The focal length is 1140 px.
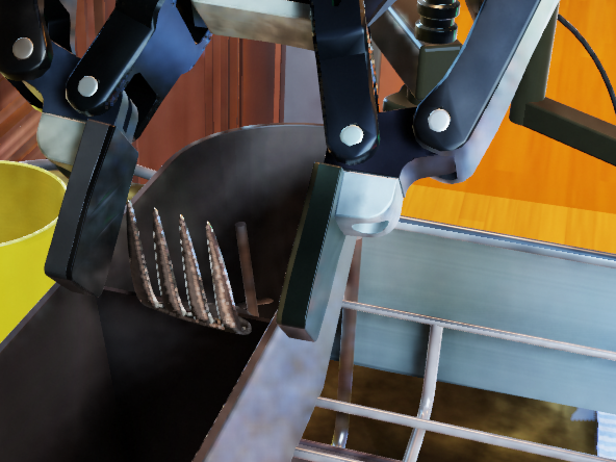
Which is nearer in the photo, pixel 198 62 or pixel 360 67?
pixel 360 67

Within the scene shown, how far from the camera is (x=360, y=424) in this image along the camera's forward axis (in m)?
0.492

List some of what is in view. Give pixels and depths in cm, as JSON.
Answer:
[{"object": "metal fork", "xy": [195, 306], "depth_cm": 27.3}]

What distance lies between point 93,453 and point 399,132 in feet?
0.428

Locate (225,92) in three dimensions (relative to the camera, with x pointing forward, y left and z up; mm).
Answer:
(1837, 133, 223)

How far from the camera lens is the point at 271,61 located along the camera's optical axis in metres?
2.079

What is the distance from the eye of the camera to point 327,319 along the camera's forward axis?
0.380 meters

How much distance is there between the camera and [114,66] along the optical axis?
0.264m

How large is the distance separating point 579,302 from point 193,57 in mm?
176

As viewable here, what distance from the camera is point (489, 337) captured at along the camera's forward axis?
16.32 inches

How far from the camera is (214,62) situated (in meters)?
1.735

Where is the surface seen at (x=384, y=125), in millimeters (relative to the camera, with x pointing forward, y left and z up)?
(257, -17, 24)

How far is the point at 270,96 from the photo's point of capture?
6.929ft

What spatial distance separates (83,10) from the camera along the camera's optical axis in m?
1.232

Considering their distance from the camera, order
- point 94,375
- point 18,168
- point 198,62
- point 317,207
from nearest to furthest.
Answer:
point 317,207, point 94,375, point 18,168, point 198,62

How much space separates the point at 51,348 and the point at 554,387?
202 mm

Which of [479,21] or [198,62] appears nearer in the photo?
[479,21]

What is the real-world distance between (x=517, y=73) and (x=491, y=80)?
21 millimetres
